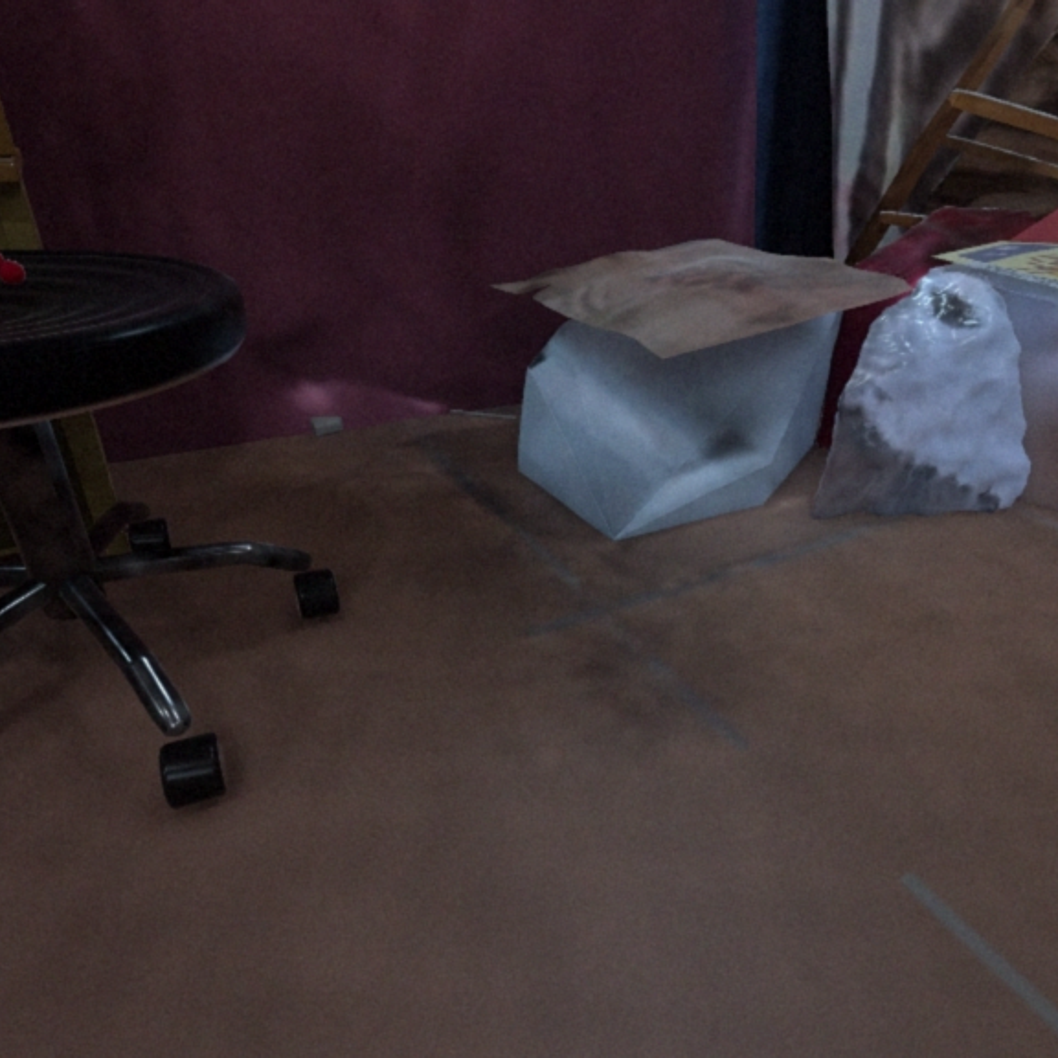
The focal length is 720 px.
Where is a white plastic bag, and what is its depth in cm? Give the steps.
Location: (959, 434)
Edge pixels: (913, 288), (921, 515)
Apparent size = √((921 - 913)² + (515 - 288)²) = 227 px
Actual size ≈ 28.0 cm
Depth = focal length × actual size / apparent size = 720 × 28.0 / 227 = 88.8 cm
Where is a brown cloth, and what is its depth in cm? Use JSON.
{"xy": [746, 287], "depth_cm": 81.1}
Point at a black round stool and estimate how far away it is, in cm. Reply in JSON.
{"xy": [45, 326], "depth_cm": 42.3}
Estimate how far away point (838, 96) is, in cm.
114.9
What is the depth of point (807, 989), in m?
0.410
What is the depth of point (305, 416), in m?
1.061
